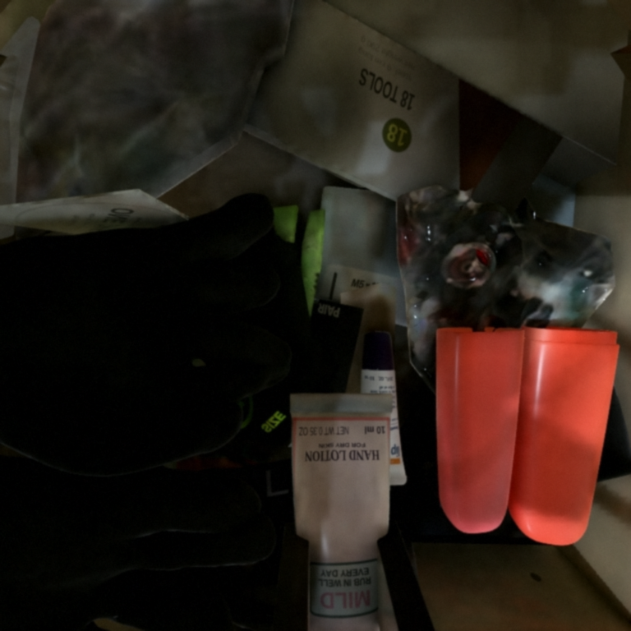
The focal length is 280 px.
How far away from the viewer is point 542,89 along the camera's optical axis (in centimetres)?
15.5

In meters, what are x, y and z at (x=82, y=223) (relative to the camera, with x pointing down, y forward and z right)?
(-0.034, 0.105, -0.087)

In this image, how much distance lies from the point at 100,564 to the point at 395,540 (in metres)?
0.105

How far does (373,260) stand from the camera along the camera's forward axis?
6.95 inches

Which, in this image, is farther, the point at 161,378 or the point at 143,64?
the point at 143,64

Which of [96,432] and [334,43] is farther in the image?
[334,43]

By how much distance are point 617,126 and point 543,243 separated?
0.243ft

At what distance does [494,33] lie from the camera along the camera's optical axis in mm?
153

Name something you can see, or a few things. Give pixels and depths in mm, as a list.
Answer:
- pink tube (347, 479): 78 mm
- clear plastic bag (452, 249): 156 mm

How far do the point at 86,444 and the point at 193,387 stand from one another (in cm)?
3.7

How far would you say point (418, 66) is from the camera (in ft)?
0.498

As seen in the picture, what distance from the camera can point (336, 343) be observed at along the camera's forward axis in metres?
0.173

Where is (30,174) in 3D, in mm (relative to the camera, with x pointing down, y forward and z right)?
(-61, 121, -122)

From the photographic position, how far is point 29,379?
8.7cm

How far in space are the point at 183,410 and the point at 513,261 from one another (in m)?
0.185

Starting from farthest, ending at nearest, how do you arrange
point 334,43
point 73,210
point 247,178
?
point 247,178 → point 334,43 → point 73,210

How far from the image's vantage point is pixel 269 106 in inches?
6.06

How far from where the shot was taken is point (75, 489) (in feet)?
0.323
